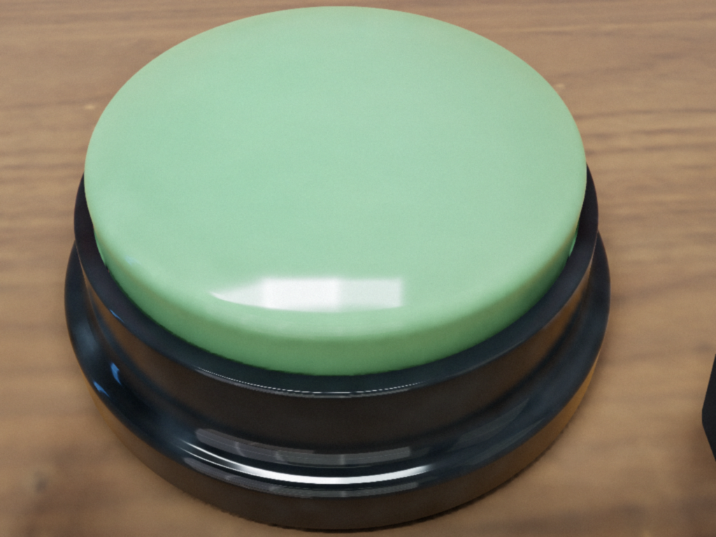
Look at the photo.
distance from camera to the green button near <438, 238>, in cm?

8.7 cm

How far is the point at <432, 182> from where the picture was taken, in cm?

9.0 cm

Compared with the point at <684, 221>, is the point at <32, 61> closer to the camera?

no

The point at <289, 317> is how far from the green button near <438, 238>, in cm?

2.0 cm

does the point at <261, 463> sit closer to the lens than the point at <703, 187> does

yes

How much distance separates the camera from the point at <310, 125>, in cm?

9.3 cm

